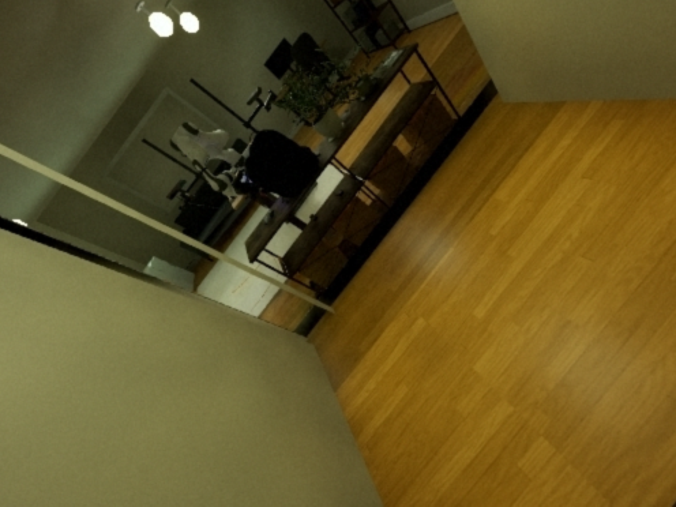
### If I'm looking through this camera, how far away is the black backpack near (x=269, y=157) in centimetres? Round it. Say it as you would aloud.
one hundred sixty-nine centimetres

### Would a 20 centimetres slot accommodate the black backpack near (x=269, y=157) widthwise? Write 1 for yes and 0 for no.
0

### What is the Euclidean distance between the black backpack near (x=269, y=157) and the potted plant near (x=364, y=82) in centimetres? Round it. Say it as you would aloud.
seventy-nine centimetres

